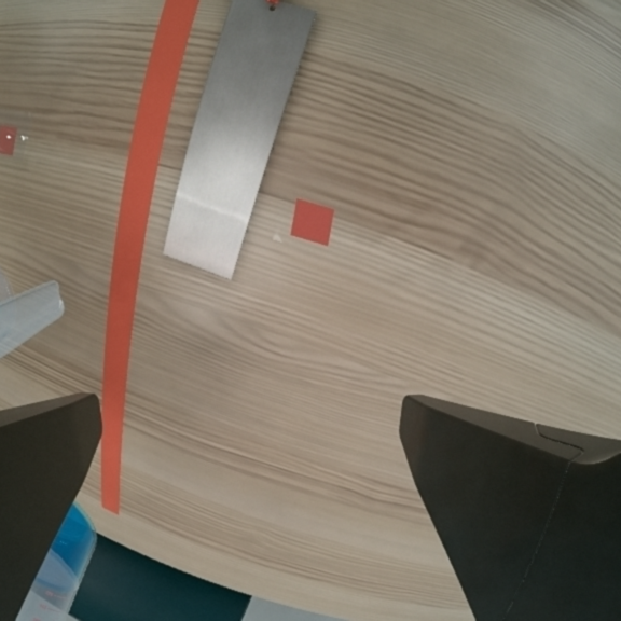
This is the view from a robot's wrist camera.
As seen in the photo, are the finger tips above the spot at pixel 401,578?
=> Yes.
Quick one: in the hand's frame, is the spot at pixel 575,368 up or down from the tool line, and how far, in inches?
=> In gripper coordinates, the vertical correction needed to align with the spot at pixel 575,368 is 1.1 in down.
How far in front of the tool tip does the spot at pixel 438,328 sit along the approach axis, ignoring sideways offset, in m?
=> Around 0.123 m to go.
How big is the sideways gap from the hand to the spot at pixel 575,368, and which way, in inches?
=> Approximately 7.7 in to the right.
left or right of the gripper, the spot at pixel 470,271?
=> That's right.
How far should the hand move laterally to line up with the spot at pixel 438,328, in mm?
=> For the spot at pixel 438,328: 100 mm to the right.
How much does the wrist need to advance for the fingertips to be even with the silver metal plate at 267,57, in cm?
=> The silver metal plate at 267,57: 10.7 cm.
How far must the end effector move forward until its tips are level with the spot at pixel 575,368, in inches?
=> 4.2 in more.
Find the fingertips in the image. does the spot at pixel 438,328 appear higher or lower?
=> The spot at pixel 438,328 is higher in the image.
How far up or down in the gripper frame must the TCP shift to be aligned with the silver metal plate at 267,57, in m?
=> The up/down move of the end effector in its own frame that lines it up with the silver metal plate at 267,57 is 0.133 m up.
